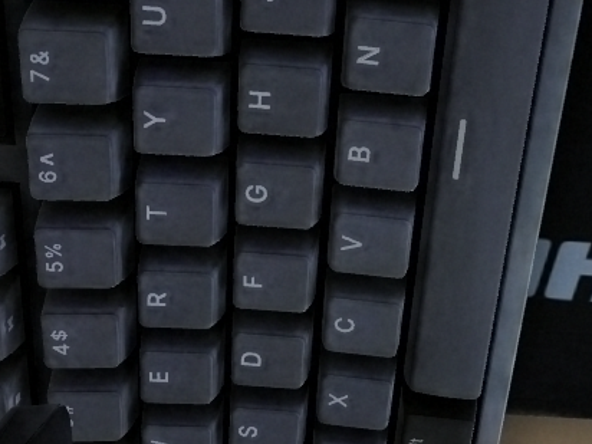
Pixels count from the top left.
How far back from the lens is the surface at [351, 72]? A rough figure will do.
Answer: 18 centimeters
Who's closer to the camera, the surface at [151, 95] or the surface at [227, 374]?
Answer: The surface at [151, 95]
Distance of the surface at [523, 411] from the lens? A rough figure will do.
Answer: 24 centimeters
